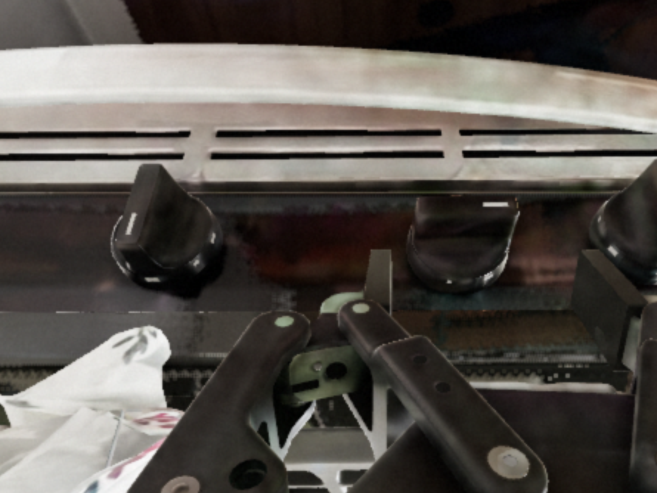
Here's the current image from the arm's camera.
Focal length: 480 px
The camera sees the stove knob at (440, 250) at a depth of 23.0 cm.
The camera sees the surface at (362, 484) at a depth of 7.7 cm.
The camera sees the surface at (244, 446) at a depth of 8.3 cm.
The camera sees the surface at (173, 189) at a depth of 25.5 cm.
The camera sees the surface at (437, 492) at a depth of 7.3 cm.
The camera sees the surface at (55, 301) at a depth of 26.1 cm.
